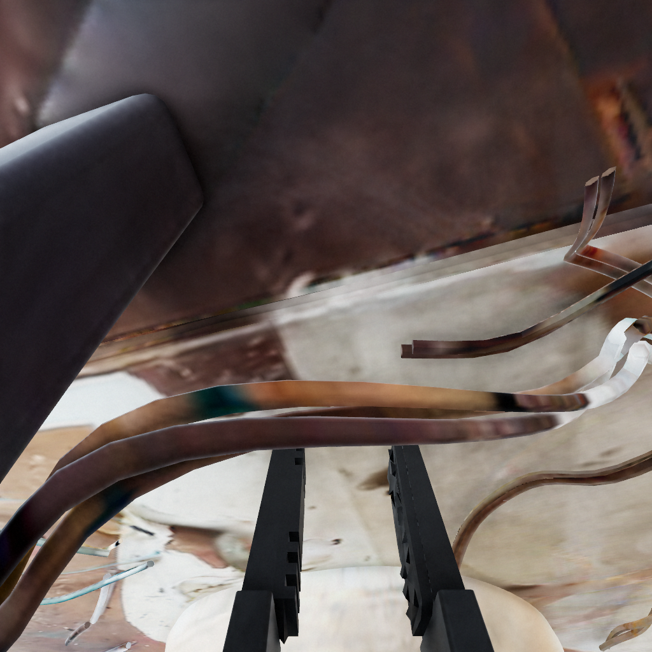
Compute the depth of the brown wires @ 99,464 in camera coordinates.
=> 0.034 metres
I want to know how far point 501,338 is from the camera.
=> 0.083 metres
Report the depth value at point 109,113.
=> 0.062 metres
depth from camera for point 645,630
=> 0.173 metres
Compute the depth of point 48,132 in camera coordinates.
=> 0.064 metres
What's the depth to point 153,174?
=> 0.067 metres
